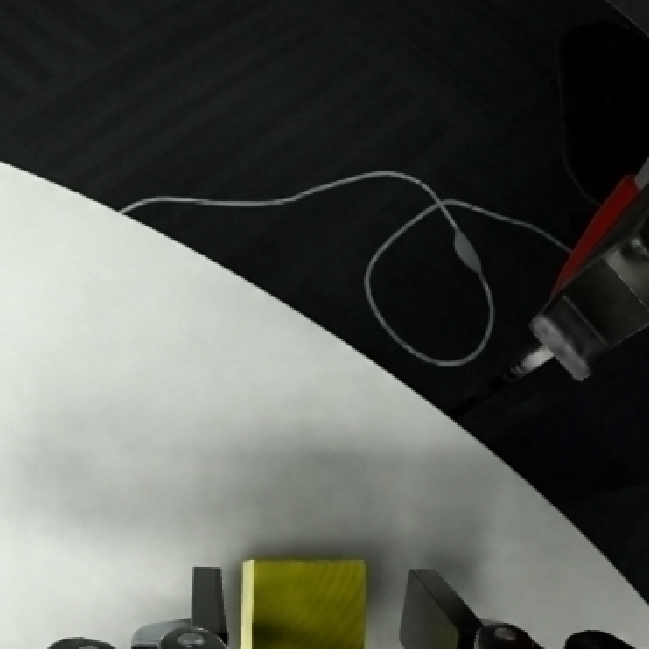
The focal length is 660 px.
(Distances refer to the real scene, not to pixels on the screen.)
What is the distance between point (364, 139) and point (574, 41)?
0.896m

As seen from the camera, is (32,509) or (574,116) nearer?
(32,509)

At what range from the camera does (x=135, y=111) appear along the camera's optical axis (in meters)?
1.077

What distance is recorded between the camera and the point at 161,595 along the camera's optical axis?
172 mm

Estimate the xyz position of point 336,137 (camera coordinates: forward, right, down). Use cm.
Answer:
(113.3, 2.8, -33.0)

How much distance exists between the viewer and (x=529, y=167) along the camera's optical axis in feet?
3.958

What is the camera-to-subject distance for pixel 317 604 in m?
0.152

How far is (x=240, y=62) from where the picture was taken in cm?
116.5

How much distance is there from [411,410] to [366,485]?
1.16 inches

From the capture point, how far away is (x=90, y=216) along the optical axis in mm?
214

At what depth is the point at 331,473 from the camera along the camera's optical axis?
0.646ft

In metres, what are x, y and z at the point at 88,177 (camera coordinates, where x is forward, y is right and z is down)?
(1.008, -0.373, -0.250)

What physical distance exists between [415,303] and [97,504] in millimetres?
885

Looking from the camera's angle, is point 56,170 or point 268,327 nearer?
point 268,327

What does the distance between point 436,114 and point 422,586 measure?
3.839ft

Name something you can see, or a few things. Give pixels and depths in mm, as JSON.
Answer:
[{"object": "small yellow cube", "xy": [327, 618], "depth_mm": 151}]

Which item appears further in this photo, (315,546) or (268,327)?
(268,327)

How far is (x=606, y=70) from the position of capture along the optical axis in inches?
10.43
